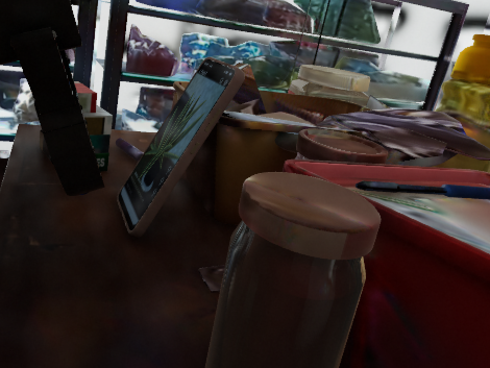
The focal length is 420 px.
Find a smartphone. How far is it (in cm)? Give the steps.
Pixel: (211, 86)
Edges: (125, 222), (228, 63)
Size in pixels = sqrt((228 - 125)**2 + (222 - 63)**2) = 189 px
Real size ~ 16.7 cm
Depth = focal length * real size / size in pixels = 420 * 16.7 / 189 = 37.1 cm
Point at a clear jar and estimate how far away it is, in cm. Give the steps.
Pixel: (256, 318)
Edges: (214, 319), (341, 358)
Size in pixels = sqrt((341 - 214)**2 + (358 - 319)**2) = 133 px
Real size ~ 6.0 cm
Depth = focal length * real size / size in pixels = 420 * 6.0 / 133 = 18.9 cm
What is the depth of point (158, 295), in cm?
29.0
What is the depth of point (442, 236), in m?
0.185
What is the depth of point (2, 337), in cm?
23.5
